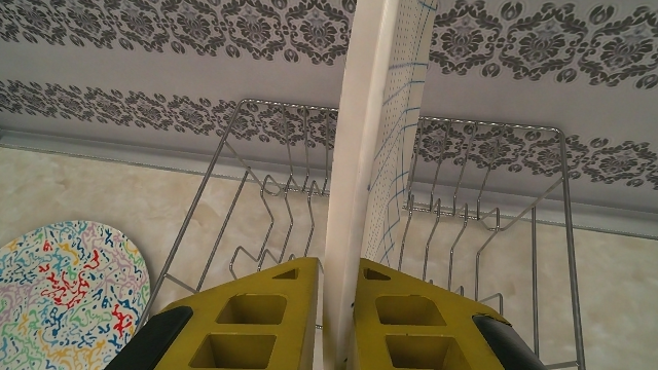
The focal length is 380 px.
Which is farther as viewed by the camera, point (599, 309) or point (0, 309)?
point (0, 309)

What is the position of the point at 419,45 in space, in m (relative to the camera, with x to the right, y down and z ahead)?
(0.062, -0.094, 0.257)

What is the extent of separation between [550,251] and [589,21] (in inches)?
9.59

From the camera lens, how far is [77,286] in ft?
1.44

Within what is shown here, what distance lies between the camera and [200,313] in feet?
0.21

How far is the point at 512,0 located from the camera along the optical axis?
271 mm

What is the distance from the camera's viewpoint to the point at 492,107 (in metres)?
0.36

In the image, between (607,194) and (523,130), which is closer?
(523,130)

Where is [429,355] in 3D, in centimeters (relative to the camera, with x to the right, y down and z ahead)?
(1.6, 2.8, 6.2)

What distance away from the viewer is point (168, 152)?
1.818 ft

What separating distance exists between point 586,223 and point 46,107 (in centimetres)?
71.3

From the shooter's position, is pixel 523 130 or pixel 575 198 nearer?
pixel 523 130

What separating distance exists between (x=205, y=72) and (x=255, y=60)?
0.218 feet

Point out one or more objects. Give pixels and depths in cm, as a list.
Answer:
- white plate [363,208]: 5.3 cm
- metal wire dish rack [575,302]: 27.2 cm

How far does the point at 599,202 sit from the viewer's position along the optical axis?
44.3 centimetres

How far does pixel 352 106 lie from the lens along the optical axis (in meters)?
0.06

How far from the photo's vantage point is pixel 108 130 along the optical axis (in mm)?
545

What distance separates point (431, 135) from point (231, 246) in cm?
26.4
